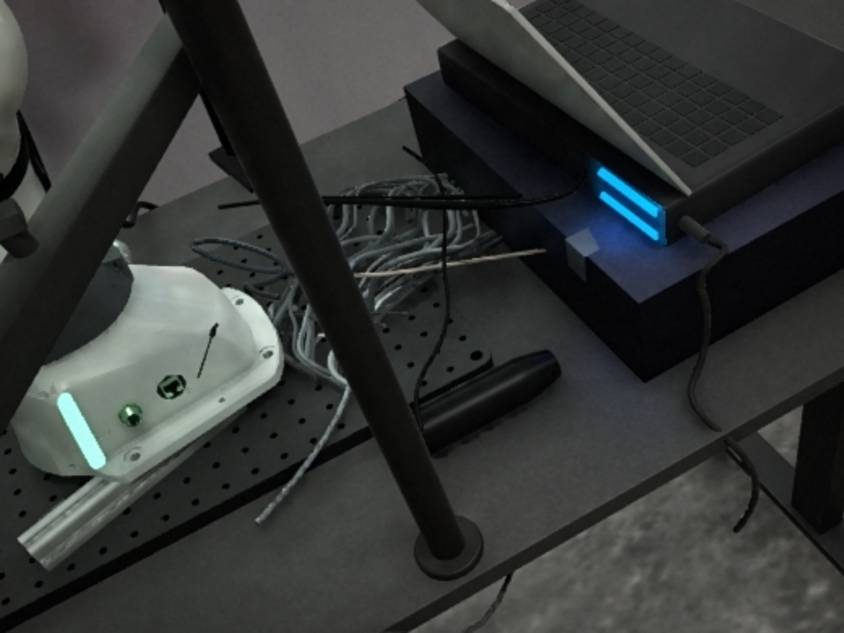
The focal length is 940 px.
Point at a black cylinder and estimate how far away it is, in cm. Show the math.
Position in the image: (521, 387)
Opposite edges: (477, 376), (499, 418)
Span in pixels = √((499 - 477)² + (418 - 376)²) = 47 px
Actual span ≈ 3.8 cm
Depth = focal length · actual span / span in pixels = 940 · 3.8 / 47 = 76.0 cm
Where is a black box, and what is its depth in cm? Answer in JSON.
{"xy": [778, 254], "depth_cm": 75.0}
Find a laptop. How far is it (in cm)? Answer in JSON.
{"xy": [658, 137], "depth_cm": 75.3}
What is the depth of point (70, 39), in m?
2.25
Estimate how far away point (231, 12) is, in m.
0.37
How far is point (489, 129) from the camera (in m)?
0.87
